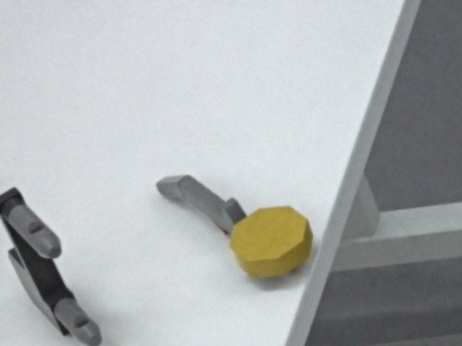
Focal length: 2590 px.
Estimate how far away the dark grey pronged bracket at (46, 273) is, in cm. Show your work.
Actual span ~ 6.1 cm
Edges: (5, 191), (82, 344)
Apparent span = sqrt((82 - 5)**2 + (344 - 191)**2) = 171 px
Depth = focal length * actual span / apparent span = 2590 * 6.1 / 171 = 92.4 cm
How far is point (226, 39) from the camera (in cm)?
108.9
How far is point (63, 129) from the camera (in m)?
1.07
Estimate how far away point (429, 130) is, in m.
2.47
